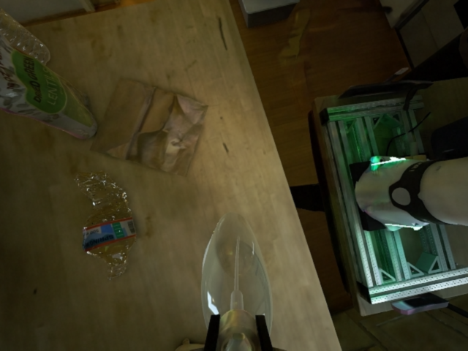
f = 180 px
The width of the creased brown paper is 201 millimeters.
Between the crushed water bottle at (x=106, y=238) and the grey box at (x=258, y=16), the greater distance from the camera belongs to the grey box.
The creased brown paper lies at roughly 383 millimeters from the camera.
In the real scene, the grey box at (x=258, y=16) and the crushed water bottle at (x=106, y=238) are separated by 1642 millimeters, point to point.
